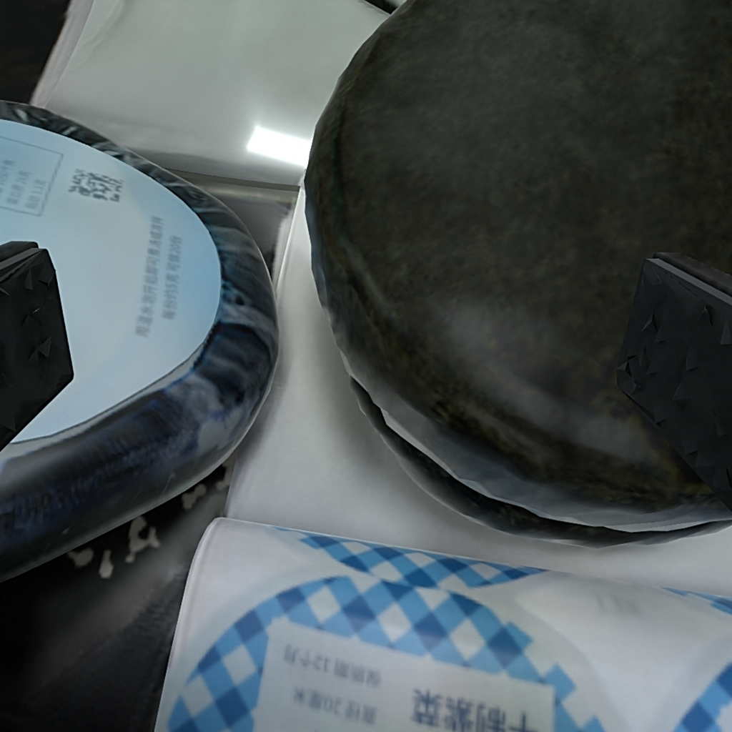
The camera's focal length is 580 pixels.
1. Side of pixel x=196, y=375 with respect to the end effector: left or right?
left
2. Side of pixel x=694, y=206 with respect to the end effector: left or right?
right
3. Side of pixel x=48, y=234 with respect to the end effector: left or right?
left
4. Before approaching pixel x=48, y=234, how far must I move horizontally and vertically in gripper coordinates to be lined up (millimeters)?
left 107, down 11
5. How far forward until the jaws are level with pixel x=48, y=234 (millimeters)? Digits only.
118
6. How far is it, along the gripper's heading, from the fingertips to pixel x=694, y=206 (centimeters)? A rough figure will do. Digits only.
6
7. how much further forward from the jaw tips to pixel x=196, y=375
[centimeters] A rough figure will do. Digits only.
9
